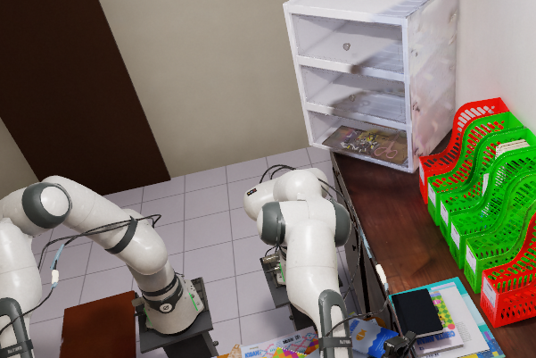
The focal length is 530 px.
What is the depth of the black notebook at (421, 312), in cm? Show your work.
True size: about 10.2 cm
Endpoints: (397, 319), (438, 308)
Size in the image = sqrt((438 - 397)^2 + (319 - 308)^2) = 42 px
Depth = focal length * true size / size in the image = 530 * 10.2 / 42 = 128.7 cm
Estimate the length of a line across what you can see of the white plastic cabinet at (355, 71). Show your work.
True size: about 55.0 cm
Endpoints: (295, 70), (455, 74)
Size in the image = sqrt((455 - 295)^2 + (74 - 70)^2) = 160 px
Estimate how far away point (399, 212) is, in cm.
168.3
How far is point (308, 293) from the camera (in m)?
1.060
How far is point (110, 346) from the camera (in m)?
2.296
